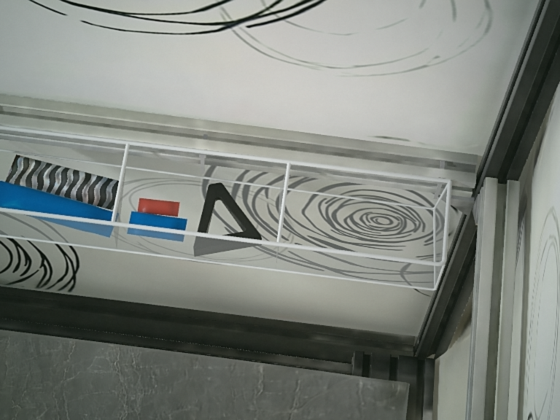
Query: What's nearer the camera in this picture, point x=246, y=400 or point x=483, y=199?
Result: Point x=483, y=199.
Query: Depth order question: does the red rectangular block at x=161, y=205 come after point x=33, y=295 going away from the camera? Reply YES or NO.
Result: NO.
Query: In terms of distance from the camera, does point x=527, y=123 exceed point x=52, y=366? Reply YES or NO.
Result: NO.
Query: Estimate the camera's range to point x=211, y=126. A rough figure will do. Write numbers in words.
Result: One hundred thirty-six centimetres.
Query: How far does the red rectangular block at x=161, y=205 sit from point x=211, y=126? A rough figure will do. Write numbers in words.
Result: Eight centimetres.
Query: I want to know how far point x=100, y=187 is from the camera. A rough figure will do. Write numbers in words.
Result: One hundred thirty-seven centimetres.
